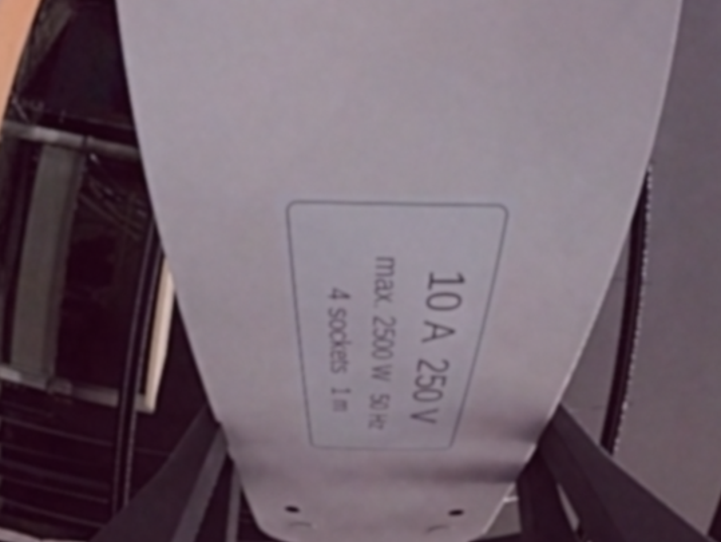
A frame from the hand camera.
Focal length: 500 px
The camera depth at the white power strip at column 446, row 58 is 2.0 inches.
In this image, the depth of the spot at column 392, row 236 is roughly 2.6 inches.
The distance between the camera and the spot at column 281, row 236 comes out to 2.6 inches.
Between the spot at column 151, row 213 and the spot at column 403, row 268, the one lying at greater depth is the spot at column 151, row 213.
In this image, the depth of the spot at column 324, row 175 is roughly 2.4 inches.
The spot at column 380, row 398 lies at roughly 3.5 inches from the camera.
